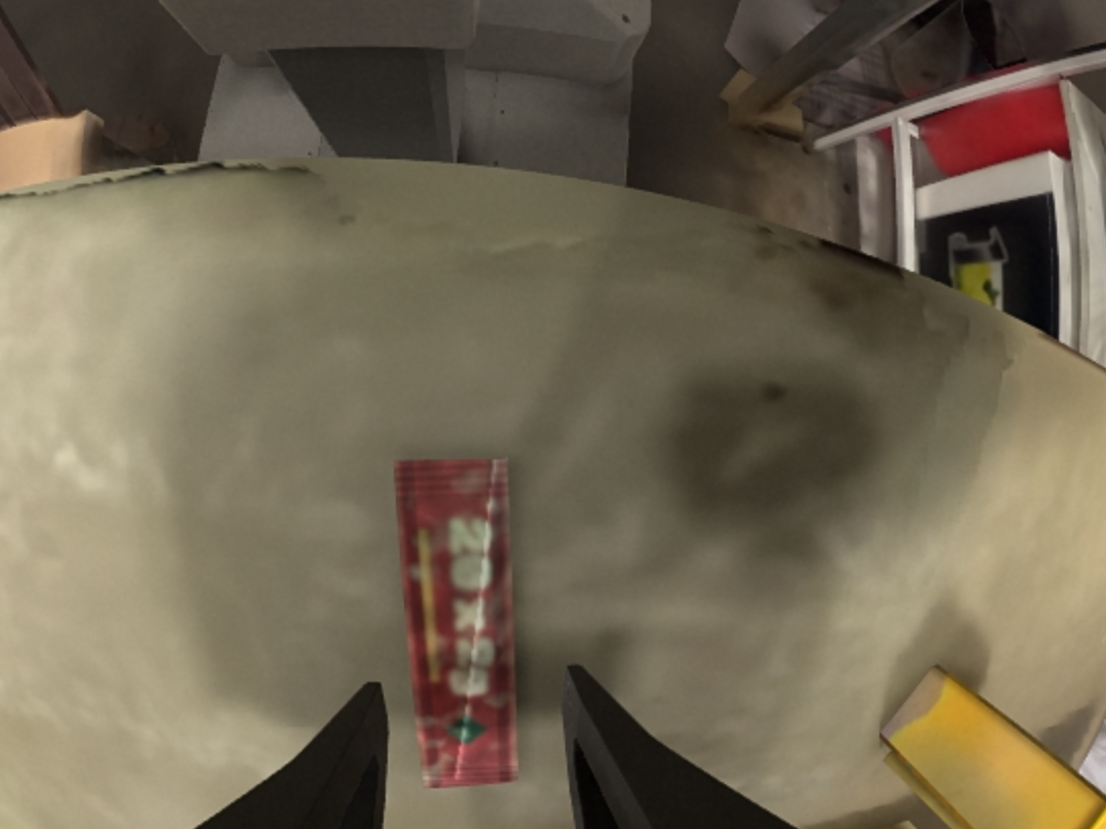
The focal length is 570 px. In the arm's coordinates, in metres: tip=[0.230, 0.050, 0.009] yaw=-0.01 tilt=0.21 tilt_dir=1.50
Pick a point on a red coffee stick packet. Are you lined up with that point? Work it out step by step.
Red coffee stick packet: at (435, 546)
Going straight down, the gripper lands at: (473, 657)
Offset right in the image ≈ -0.007 m
Offset up in the image ≈ 0.027 m
Image right, in the arm's axes = (cos(yaw), sin(yaw)) = (cos(-0.01), sin(-0.01)) = (1.000, -0.010)
Image up, in the arm's axes = (-sin(yaw), cos(yaw)) = (0.010, 1.000)
Move = offset right × image right + offset up × image up = -0.007 × (1.000, -0.010) + 0.027 × (0.010, 1.000) = (-0.007, 0.027) m
New position = tip + move = (0.230, 0.050) + (-0.007, 0.027) = (0.223, 0.077) m
Length of the move = √((-0.007)² + 0.027²) = 0.028 m
Lined up (within 0.02 m)? 0.028 ≥ 0.02, so no
